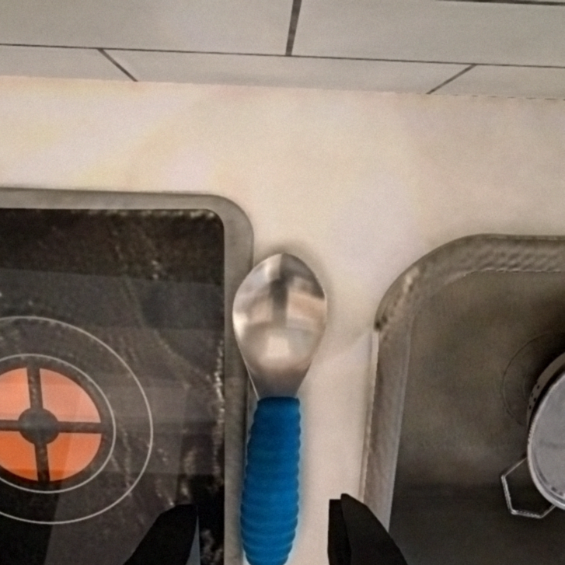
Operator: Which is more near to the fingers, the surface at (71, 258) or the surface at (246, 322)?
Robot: The surface at (246, 322).
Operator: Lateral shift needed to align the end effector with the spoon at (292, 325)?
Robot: 1.0 centimetres to the right.
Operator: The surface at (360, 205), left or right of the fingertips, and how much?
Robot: 3.4 centimetres to the right.
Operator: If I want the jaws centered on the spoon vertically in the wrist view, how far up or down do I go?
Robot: 5.8 centimetres up.
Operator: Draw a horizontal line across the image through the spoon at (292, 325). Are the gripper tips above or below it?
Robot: Below.
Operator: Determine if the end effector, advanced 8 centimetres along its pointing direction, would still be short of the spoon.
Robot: No.
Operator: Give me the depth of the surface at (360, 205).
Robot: Around 15.8 centimetres.
